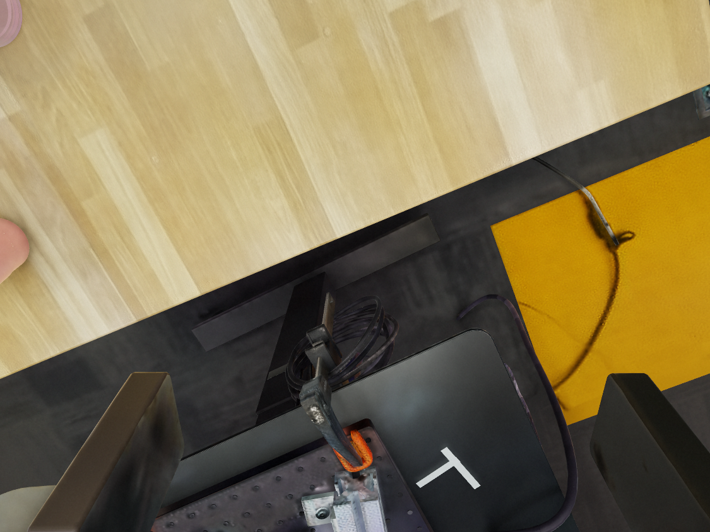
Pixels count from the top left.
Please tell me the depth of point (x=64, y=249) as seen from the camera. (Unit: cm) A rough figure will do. 46 centimeters
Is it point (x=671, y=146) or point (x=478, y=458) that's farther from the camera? Point (x=671, y=146)
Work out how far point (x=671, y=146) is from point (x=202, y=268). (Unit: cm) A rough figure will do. 111 centimeters
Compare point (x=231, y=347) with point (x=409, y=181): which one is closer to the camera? Point (x=409, y=181)
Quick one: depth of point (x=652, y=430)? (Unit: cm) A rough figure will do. 9 centimeters
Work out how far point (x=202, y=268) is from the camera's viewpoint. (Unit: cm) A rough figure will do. 47 centimeters
